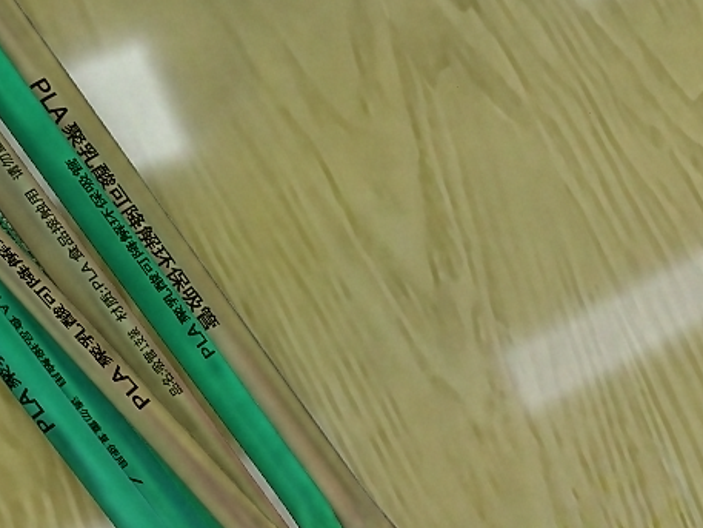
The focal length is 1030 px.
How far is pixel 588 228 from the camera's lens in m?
0.36

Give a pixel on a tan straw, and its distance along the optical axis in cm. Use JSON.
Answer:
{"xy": [357, 507], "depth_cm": 32.5}

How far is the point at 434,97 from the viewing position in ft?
1.16

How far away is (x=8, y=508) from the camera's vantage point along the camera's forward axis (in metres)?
0.30

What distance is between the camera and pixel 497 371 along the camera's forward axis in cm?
34.7

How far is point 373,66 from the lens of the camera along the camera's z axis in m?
0.35

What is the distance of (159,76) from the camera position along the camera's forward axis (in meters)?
0.33

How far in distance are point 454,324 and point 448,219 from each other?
0.04 metres

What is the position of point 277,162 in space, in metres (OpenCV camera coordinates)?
(-0.024, -0.033, 0.336)

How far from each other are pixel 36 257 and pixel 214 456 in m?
0.08

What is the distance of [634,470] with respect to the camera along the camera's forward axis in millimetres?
355

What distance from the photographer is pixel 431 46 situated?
0.35m

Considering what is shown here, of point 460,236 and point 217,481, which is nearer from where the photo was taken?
point 217,481

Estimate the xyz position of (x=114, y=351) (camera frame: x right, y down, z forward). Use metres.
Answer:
(-0.069, 0.026, 0.308)

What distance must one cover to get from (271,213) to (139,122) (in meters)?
0.05

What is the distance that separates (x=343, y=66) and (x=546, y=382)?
12.7cm

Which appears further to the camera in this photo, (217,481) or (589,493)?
(589,493)
